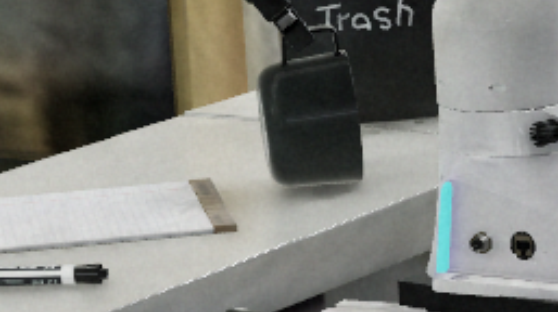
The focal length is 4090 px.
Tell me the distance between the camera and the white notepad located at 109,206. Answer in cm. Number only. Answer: 383
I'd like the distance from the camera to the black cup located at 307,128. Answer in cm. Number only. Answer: 383
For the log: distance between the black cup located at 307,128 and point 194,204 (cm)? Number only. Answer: 13
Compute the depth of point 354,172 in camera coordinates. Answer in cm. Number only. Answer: 386
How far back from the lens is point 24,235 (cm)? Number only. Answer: 374
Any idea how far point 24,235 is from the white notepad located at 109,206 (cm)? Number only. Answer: 12
